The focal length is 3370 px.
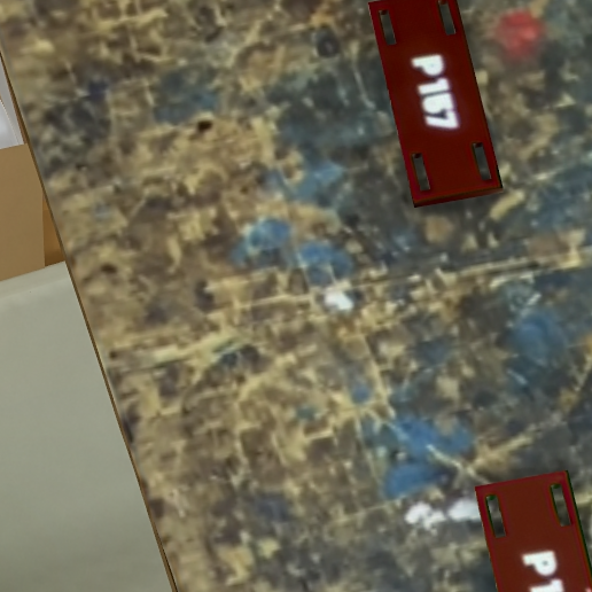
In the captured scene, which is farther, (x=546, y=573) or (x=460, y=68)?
(x=460, y=68)

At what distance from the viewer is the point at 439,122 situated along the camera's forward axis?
1072mm

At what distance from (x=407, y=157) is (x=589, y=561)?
154 mm

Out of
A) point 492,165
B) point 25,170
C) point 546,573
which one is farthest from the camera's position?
point 25,170

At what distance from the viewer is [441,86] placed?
1.08 meters

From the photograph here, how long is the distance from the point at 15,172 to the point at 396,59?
2.507 feet

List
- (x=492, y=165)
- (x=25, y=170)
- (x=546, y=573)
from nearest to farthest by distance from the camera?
(x=546, y=573), (x=492, y=165), (x=25, y=170)

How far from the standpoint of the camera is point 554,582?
98.4cm

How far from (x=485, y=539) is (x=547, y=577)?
22 millimetres

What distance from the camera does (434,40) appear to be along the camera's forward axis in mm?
1089

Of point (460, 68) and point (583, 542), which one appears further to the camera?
point (460, 68)

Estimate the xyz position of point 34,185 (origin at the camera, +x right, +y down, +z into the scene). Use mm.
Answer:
(-142, -60, 1836)

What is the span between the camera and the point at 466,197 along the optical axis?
1.06 meters

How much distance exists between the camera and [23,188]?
183.7cm

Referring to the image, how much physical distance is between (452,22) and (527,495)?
6.96 inches

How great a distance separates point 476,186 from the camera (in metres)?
1.06

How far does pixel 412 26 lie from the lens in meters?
1.09

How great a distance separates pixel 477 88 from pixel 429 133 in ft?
0.08

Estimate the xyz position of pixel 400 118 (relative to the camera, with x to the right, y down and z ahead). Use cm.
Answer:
(3.3, -5.6, 107.4)

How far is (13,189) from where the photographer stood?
1.84m

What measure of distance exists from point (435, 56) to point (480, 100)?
0.074 feet

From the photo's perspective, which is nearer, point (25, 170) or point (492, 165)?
point (492, 165)

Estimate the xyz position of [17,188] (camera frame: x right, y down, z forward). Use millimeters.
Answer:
(-151, -58, 1836)
